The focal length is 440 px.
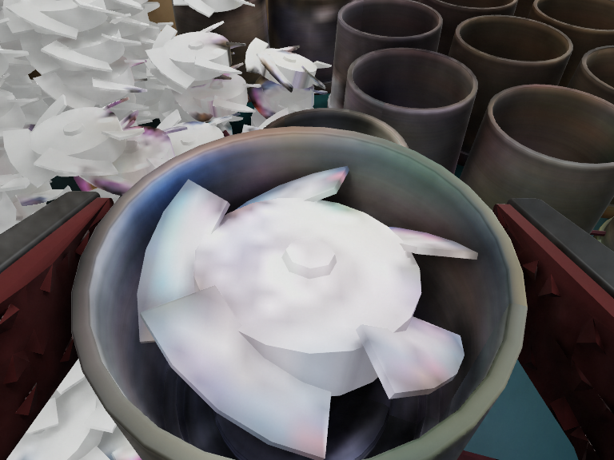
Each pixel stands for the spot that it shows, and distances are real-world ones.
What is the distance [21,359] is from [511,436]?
153 millimetres

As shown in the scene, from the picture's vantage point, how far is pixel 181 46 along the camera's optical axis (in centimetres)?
21.3

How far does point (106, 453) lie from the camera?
5.30 inches

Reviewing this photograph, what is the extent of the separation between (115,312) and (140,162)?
12.2 cm

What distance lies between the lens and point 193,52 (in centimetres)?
20.9

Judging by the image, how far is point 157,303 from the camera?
0.200ft

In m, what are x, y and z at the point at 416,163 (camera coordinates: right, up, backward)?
(0.018, 0.011, -0.071)

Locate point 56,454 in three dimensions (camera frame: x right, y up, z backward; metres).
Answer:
(-0.070, -0.063, -0.122)

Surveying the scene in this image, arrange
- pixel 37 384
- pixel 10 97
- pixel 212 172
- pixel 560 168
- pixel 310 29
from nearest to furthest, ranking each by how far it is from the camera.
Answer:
pixel 37 384
pixel 212 172
pixel 560 168
pixel 10 97
pixel 310 29

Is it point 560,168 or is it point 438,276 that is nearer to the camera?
point 438,276

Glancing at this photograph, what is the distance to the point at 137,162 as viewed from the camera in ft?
0.561

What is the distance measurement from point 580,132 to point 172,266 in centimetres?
19.7

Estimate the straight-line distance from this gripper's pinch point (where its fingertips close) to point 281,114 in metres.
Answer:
0.179

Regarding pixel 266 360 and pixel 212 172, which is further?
pixel 212 172

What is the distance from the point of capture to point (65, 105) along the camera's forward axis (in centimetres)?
17.2

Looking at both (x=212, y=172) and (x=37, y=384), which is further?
(x=212, y=172)

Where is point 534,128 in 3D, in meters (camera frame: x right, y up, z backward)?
(0.105, 0.047, -0.203)

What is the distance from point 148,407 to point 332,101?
23.2 cm

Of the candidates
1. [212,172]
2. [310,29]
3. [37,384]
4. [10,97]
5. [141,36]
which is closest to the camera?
[37,384]

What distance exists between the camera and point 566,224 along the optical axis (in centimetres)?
5.9

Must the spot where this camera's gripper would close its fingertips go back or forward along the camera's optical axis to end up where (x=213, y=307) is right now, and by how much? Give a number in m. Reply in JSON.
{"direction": "back", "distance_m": 0.021}

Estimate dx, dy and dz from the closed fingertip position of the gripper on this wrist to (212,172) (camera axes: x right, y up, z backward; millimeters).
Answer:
(-16, 13, -4)

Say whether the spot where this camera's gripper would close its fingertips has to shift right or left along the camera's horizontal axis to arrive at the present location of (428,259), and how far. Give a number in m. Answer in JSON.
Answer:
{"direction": "right", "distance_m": 0.023}

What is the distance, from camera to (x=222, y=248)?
63 mm

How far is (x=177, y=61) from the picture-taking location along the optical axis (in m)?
0.203

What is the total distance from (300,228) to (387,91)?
0.588 ft

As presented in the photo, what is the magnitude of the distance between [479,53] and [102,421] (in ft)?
0.709
